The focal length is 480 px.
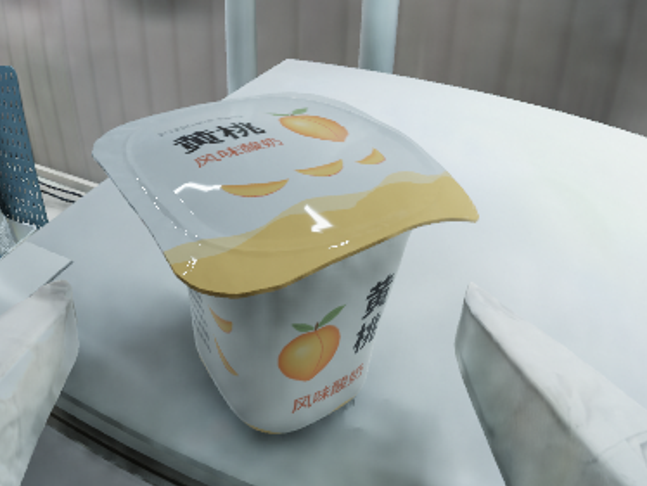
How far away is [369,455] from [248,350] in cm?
4.3

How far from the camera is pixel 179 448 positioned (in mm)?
103

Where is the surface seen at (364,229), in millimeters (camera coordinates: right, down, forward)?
(6, -2, 76)

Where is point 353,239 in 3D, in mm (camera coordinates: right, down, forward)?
(5, -1, 73)

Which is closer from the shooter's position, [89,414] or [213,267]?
[213,267]

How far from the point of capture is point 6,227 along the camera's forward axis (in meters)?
0.737

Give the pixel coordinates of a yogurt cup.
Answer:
[241, 220]

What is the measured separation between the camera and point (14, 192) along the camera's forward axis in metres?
0.730

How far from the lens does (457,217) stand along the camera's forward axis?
0.287ft

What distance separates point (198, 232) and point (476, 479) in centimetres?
8.6

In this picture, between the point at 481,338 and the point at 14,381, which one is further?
the point at 481,338

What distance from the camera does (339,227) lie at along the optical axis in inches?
2.97

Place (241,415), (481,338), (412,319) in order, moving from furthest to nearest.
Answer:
(412,319), (241,415), (481,338)

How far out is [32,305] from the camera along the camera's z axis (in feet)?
0.276

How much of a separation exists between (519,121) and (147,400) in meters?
0.274

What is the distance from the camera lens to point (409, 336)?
0.455ft

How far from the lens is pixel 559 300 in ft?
0.509

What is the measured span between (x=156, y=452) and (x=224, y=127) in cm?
7.9
